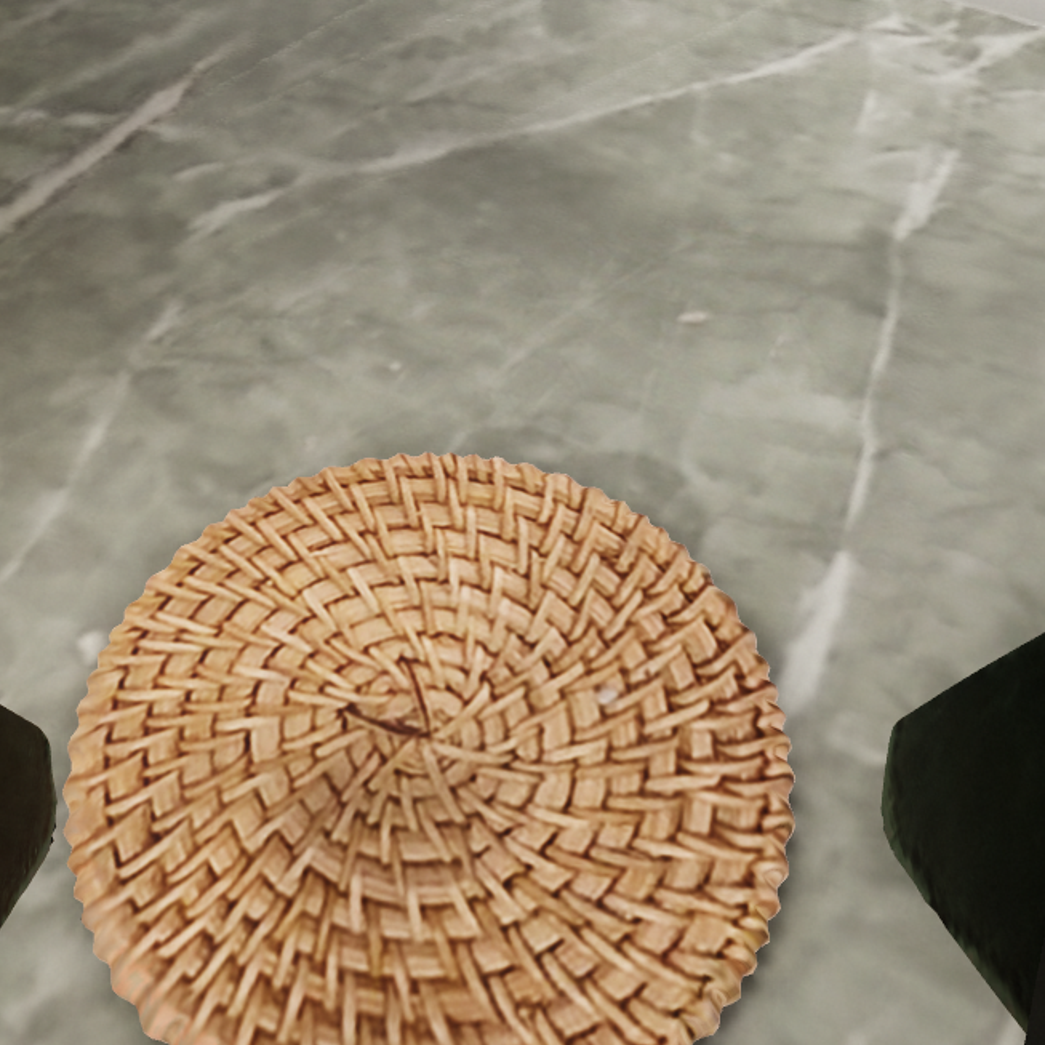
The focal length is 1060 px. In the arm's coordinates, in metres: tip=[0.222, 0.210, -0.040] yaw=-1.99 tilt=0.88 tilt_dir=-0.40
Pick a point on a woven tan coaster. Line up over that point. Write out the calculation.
Woven tan coaster: at (343, 786)
Spot straight below the gripper: (478, 832)
Gap right in the picture ≈ -0.018 m
Gap up in the picture ≈ 0.006 m
Picture right, in the arm's axes = (cos(yaw), sin(yaw)) = (cos(-1.99), sin(-1.99)) = (-0.407, -0.913)
Picture up, in the arm's axes = (-sin(yaw), cos(yaw)) = (0.913, -0.407)
Move = gap right × picture right + gap up × picture up = -0.018 × (-0.407, -0.913) + 0.006 × (0.913, -0.407) = (0.013, 0.014) m
New position = tip + move = (0.222, 0.210) + (0.013, 0.014) = (0.235, 0.224) m
Length of the move = √(0.013² + 0.014²) = 0.019 m
Lined up to begin with (within 0.02 m)? 0.019 < 0.02, so yes
